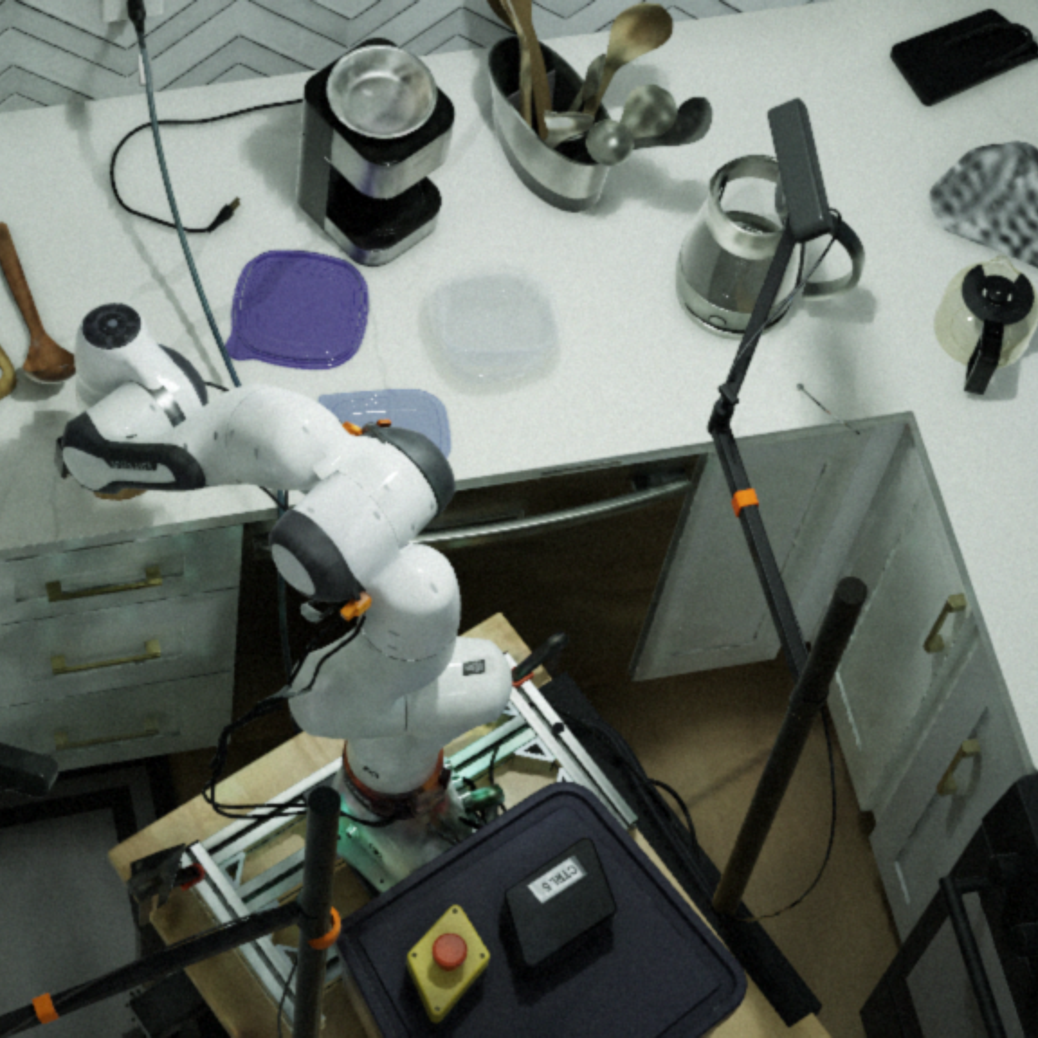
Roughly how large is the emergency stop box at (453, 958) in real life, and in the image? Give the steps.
Physical span ≈ 10.3 cm
Edges: (415, 1000), (476, 933)
Apparent span = √((476 - 415)² + (1000 - 933)²) = 91 px
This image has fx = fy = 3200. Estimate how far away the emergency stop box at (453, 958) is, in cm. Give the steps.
Distance from the camera = focal length · physical span / apparent span = 3200 · 10.3 / 91 = 362.2 cm
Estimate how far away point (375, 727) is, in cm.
363.0
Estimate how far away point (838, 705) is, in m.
4.71
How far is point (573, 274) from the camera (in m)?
4.16
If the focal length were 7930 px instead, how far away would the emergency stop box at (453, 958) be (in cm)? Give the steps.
Distance from the camera = focal length · physical span / apparent span = 7930 · 10.3 / 91 = 897.6 cm
